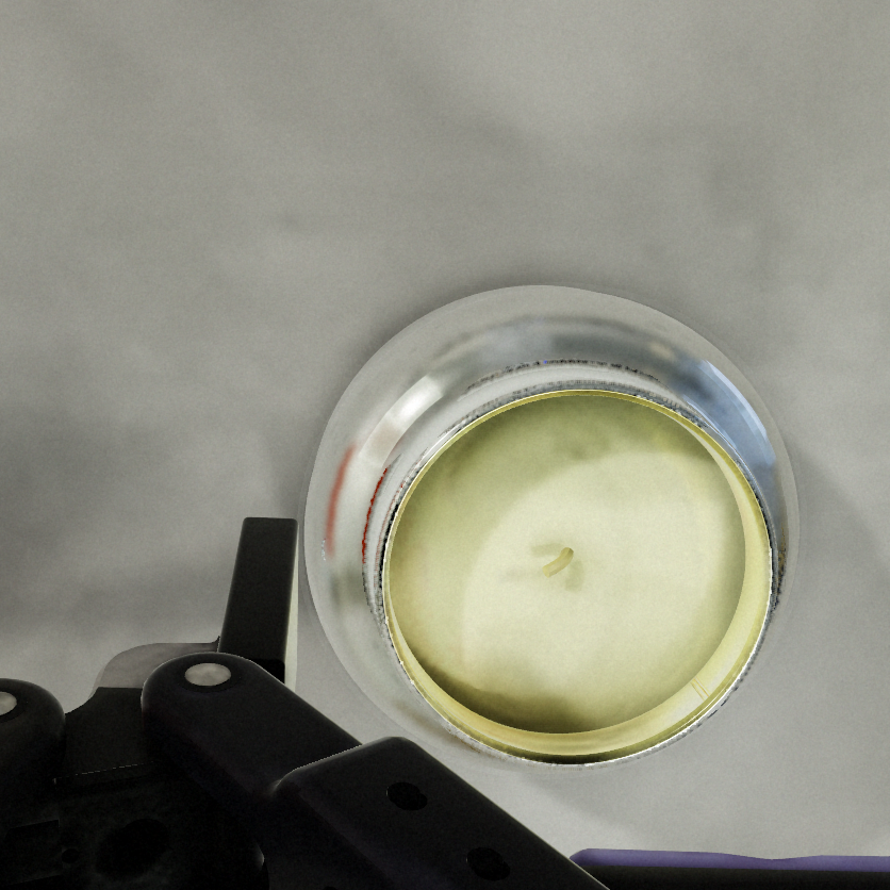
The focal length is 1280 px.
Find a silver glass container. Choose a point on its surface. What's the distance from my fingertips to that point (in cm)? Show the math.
Where the fingertips would meet: at (599, 565), depth: about 17.1 cm
Silver glass container: at (570, 455), depth: about 19.5 cm
Forward = object depth - fingertip depth = 19.5 - 17.1 = 2.4 cm
Right of the fingertips: about 0.0 cm
Down from the fingertips: about -1.6 cm
Straight-line distance = sqrt(forward^2 + right^2 + down^2) = sqrt(2.4^2 + 0.0^2 + (-1.6)^2) = 2.9 cm
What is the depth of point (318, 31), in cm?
22.7
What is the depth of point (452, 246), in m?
0.234
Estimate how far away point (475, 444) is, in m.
0.195
